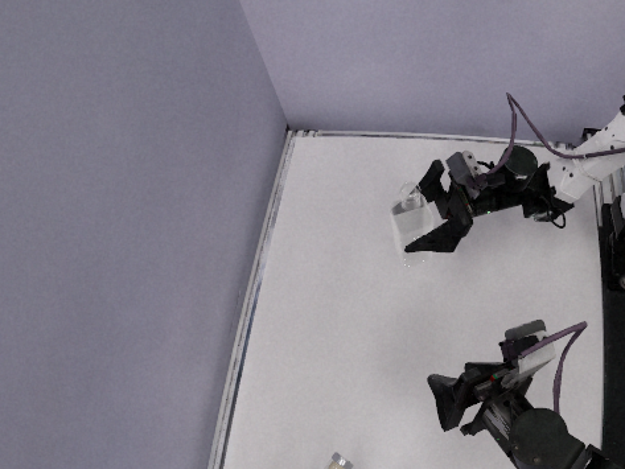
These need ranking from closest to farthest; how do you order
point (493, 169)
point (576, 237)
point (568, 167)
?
point (493, 169)
point (568, 167)
point (576, 237)

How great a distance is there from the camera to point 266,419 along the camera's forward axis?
898 millimetres

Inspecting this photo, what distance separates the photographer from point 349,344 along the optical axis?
93.4 cm

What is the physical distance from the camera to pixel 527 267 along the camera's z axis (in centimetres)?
92.3

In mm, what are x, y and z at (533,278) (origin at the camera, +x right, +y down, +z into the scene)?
(437, 81, 910)

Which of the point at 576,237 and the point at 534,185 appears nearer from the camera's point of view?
the point at 534,185

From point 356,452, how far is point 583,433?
42.4cm

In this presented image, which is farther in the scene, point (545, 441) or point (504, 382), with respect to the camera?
point (504, 382)

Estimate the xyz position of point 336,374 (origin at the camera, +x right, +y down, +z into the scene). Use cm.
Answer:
(4.4, 26.5, 91.1)

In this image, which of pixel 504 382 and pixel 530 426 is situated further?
pixel 504 382

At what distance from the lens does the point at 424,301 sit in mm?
940

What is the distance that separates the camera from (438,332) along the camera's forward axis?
0.905 metres

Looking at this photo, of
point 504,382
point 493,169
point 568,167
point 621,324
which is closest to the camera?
point 504,382

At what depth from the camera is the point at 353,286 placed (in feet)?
3.246

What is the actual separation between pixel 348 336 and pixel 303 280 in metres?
0.155

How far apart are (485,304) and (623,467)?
530mm

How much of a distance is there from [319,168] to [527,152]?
0.550 m

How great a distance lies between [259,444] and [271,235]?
18.08 inches

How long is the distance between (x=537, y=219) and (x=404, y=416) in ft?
1.380

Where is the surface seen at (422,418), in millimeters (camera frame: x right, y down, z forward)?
(198, 331, 835)

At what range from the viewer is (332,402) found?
88.7cm

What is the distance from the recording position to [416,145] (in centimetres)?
111.9

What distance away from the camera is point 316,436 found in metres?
0.862
